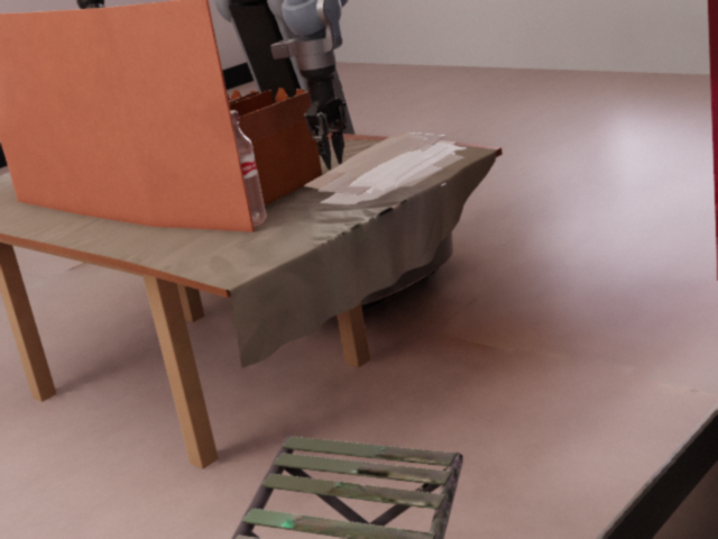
1. How far back from the lens is the clear water bottle at (255, 191), in feet?
6.5
2. How far away from the viewer does the folding camp stool at (440, 458) sit, in feet?
5.2
3. Estimate the distance between the camera and the translucent plastic sheet at (343, 186). Answer in feet.
6.9
4. Work out how far the clear water bottle at (255, 191) is from the large cardboard backboard at (137, 90). Answer in feet.
1.0
5. What distance is the large cardboard backboard at (137, 90) from the camera at, in feet?
6.5
